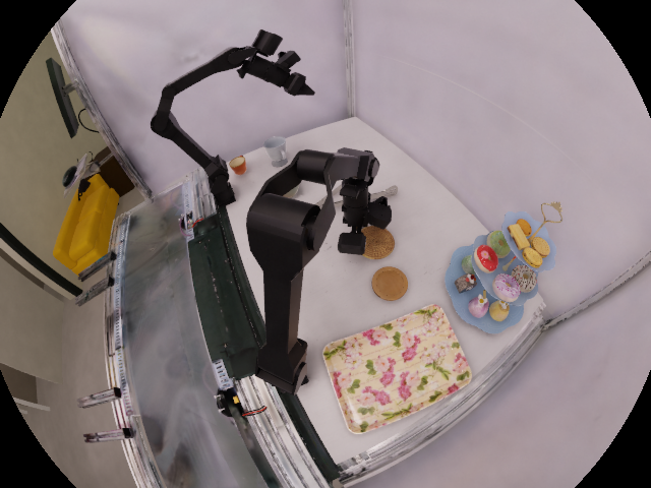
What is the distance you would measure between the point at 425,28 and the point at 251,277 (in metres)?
0.89

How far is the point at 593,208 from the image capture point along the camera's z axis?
28.8 centimetres

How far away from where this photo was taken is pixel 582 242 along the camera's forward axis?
34.1 centimetres

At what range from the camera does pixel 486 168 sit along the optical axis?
0.57 metres

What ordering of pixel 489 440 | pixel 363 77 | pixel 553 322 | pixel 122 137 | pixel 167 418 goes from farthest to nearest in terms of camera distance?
pixel 363 77 > pixel 122 137 > pixel 553 322 > pixel 167 418 > pixel 489 440

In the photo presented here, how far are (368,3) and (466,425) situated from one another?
1319mm

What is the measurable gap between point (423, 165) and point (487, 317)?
1.958 ft

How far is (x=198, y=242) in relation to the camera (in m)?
0.70

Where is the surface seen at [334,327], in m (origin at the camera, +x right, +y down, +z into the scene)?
(0.020, 0.192, 0.526)

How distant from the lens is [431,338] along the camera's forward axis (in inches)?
19.10

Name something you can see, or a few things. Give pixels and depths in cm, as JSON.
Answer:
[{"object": "pink purple sweet", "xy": [477, 307], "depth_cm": 48.0}, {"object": "light blue grey cup", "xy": [277, 149], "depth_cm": 79.6}, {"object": "red donut", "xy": [491, 261], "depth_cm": 44.0}, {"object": "purple donut", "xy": [506, 290], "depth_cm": 39.0}, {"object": "rectangular yellow biscuit", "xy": [517, 238], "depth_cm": 36.4}, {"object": "floral tray", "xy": [395, 350], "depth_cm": 48.0}]

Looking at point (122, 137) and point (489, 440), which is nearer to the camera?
point (489, 440)

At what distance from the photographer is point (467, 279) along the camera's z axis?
50.5 centimetres

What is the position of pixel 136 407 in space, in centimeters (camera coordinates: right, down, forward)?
(-52.4, 45.4, 40.9)

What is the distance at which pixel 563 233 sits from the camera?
0.39 m

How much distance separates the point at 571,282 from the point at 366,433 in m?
0.64

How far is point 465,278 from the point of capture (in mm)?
514
